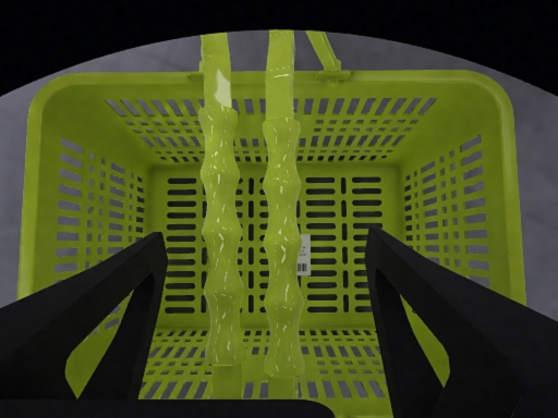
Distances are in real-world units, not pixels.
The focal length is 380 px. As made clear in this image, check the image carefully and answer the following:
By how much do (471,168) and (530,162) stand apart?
209mm

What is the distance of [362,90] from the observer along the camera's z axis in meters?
0.28

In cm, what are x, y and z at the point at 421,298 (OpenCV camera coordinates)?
(3.2, 2.0, 8.5)

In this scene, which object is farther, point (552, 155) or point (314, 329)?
point (552, 155)

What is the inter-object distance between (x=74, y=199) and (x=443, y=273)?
0.977 feet

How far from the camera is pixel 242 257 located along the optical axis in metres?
0.43

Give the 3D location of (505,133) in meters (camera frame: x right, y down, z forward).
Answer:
(0.159, -0.053, 0.268)

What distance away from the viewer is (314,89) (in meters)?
0.28

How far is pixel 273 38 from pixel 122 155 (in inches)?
11.45

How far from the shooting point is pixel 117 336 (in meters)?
0.11

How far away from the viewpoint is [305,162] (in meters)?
0.44

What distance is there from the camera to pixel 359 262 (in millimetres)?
441

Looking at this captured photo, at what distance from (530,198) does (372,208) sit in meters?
0.19

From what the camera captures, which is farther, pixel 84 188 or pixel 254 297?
pixel 254 297

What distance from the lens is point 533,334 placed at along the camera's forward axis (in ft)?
0.20

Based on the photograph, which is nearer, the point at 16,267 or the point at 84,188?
the point at 84,188

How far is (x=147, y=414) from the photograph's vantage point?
53mm
